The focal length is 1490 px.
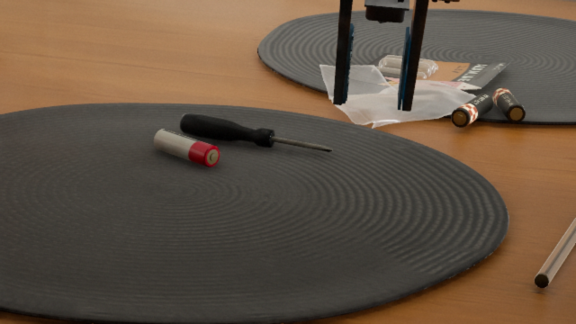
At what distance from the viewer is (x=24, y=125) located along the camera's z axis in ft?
3.329

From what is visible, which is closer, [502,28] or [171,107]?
[171,107]

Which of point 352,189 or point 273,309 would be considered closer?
point 273,309

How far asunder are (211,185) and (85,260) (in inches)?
5.64

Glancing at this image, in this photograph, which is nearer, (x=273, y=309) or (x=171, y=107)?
(x=273, y=309)

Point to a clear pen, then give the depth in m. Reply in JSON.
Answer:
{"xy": [562, 246], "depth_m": 0.817}

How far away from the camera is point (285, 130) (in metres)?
1.030

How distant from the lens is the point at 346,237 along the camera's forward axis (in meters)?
0.833

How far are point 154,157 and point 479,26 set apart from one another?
0.509 meters

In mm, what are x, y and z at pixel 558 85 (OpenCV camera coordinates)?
(214, -60, 1178)

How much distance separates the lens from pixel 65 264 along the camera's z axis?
0.778 meters

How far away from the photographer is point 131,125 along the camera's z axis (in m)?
1.026

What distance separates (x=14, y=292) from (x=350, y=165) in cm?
28.9

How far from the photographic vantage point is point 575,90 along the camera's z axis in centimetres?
116.6

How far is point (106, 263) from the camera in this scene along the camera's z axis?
78.1 cm

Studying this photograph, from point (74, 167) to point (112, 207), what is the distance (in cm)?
7.8

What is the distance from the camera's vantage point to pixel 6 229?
0.824 metres

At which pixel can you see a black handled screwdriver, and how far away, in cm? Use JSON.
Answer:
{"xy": [230, 129], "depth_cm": 99.0}

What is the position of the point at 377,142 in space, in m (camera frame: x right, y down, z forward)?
(0.061, -0.013, 1.008)
